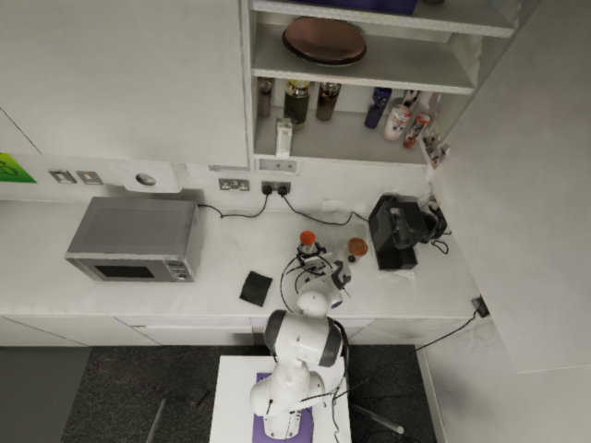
I'd like the distance from the camera to the clear whitish container seen at (287, 122).
1) 527.3cm
2) 143.5cm
3) 275.0cm
4) 74.8cm
4
Is the brown plate seen at (307, 40) farther from the camera than the spot at pixel (224, 413)?
1) No
2) Yes
1
Which sits further from the lens, the grey microwave seen at (138, 226) or the black coffee machine seen at (393, 250)?
1) the grey microwave
2) the black coffee machine
2
Camera distance of the dark cloth seen at (250, 293)?
1) 128.7cm
2) 315.5cm
3) 201.5cm
4) 82.2cm
1
Of the two, the spot at pixel (358, 119) and the spot at pixel (165, 227), which one is farther back?
1) the spot at pixel (358, 119)
2) the spot at pixel (165, 227)
2
Report the depth value at the spot at pixel (118, 377).
1) 182.5cm
2) 802.7cm
3) 382.7cm
1
Does the spot at pixel (208, 399) or the spot at pixel (265, 329) sit farther from the camera?
1) the spot at pixel (208, 399)
2) the spot at pixel (265, 329)
1
What's the straight distance from the dark cloth seen at (250, 293) over to the brown plate seen at (307, 40)?
1) 51.0cm
2) 13.1cm
3) 25.8cm
4) 100.7cm
4
